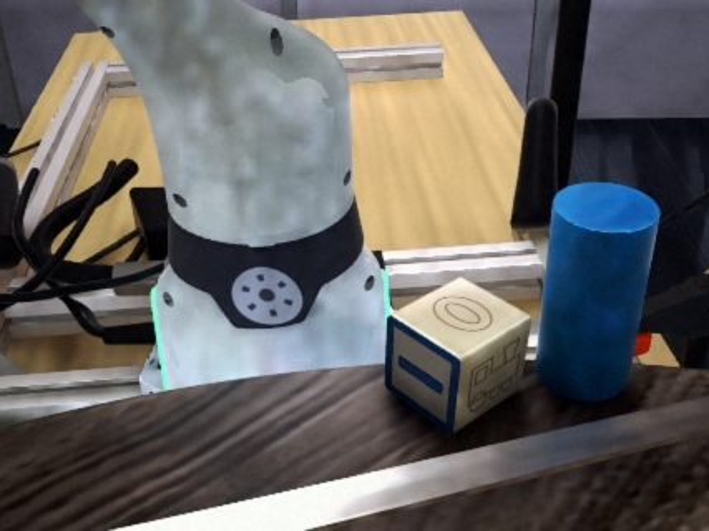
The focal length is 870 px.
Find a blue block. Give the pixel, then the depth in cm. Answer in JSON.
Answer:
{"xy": [623, 239], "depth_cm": 23.2}

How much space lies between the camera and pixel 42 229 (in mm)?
710

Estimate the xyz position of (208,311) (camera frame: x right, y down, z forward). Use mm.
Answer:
(-85, 27, 509)

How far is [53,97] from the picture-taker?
114.2 cm

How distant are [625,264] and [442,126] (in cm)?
80.3

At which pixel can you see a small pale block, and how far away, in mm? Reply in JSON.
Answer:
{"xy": [469, 367], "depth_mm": 240}

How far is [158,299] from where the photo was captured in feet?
1.766

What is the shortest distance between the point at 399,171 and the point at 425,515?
0.722 metres

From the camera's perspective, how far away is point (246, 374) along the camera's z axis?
0.520m

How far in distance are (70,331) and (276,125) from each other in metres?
0.353

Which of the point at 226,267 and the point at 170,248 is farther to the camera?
the point at 170,248

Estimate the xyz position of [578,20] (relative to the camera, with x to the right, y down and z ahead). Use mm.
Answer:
(199, -218, 772)

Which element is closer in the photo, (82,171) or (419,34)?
(82,171)

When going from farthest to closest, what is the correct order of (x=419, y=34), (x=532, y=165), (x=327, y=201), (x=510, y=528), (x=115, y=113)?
(x=419, y=34), (x=115, y=113), (x=532, y=165), (x=327, y=201), (x=510, y=528)

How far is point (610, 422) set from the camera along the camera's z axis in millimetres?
228

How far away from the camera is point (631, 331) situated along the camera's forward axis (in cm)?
25.3

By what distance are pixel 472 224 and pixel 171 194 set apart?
0.410 metres

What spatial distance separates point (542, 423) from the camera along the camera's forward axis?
0.842ft

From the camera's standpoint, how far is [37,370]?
67.7 cm
